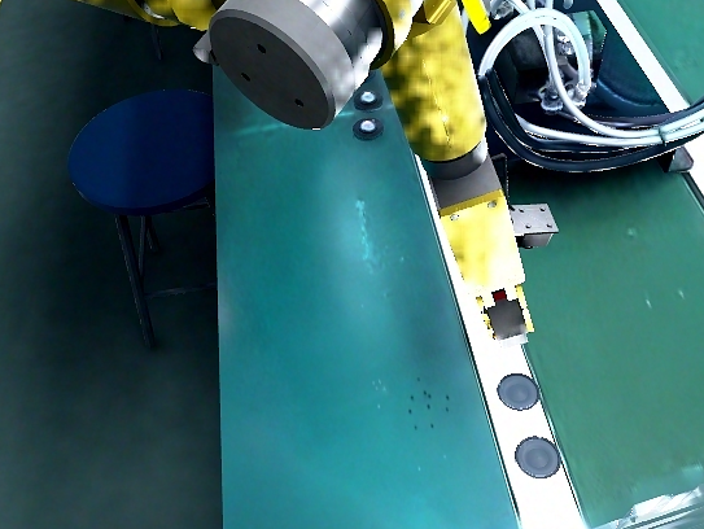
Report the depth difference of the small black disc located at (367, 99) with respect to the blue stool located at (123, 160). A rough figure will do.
-0.4 m
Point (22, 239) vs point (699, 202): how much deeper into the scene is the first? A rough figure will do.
1.1 m
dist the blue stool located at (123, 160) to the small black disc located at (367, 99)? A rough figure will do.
0.6 m
